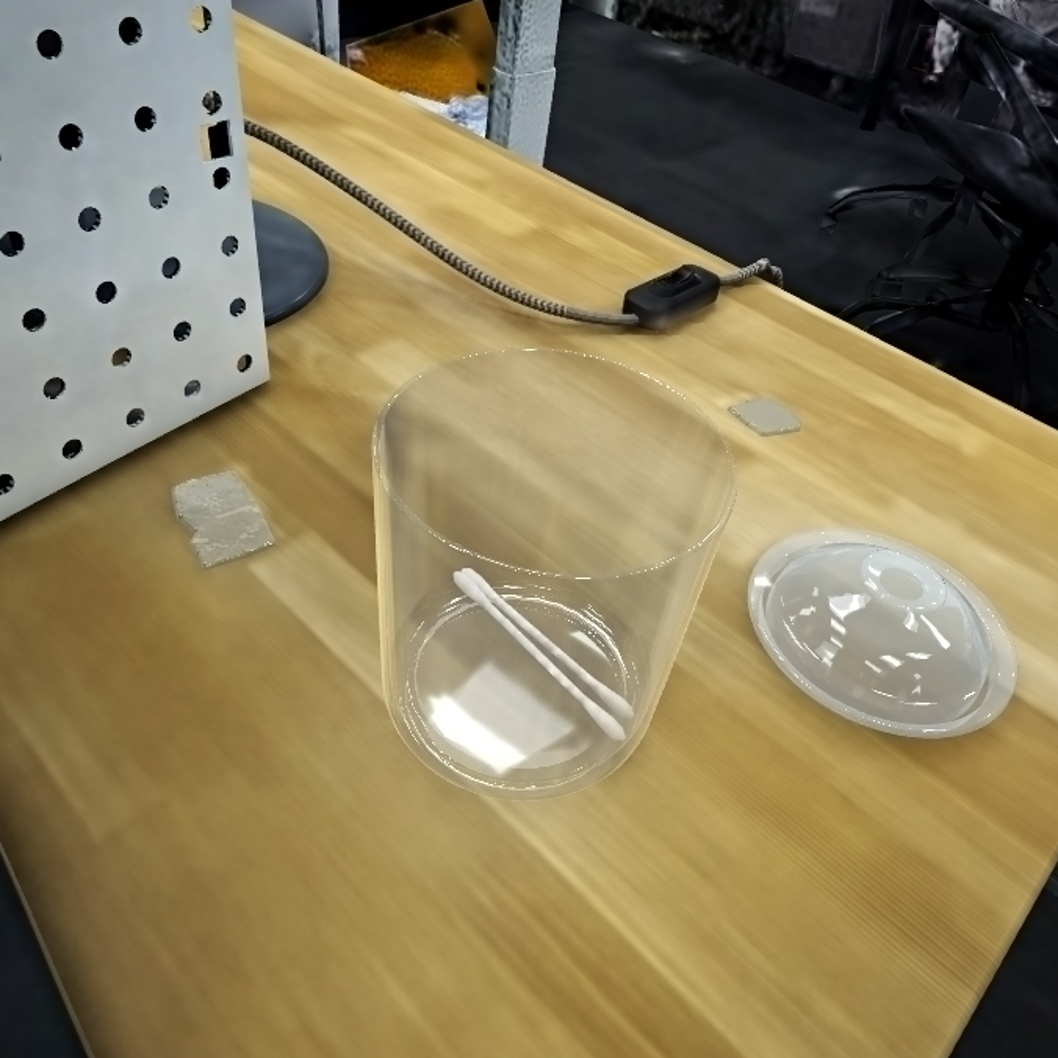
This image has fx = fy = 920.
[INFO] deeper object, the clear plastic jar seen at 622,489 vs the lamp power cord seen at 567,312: the lamp power cord
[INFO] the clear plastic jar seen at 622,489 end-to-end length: 12.3 cm
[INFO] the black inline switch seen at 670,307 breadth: 2.4 cm
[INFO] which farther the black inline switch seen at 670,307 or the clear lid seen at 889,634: the black inline switch
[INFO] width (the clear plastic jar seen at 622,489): 7.9 cm
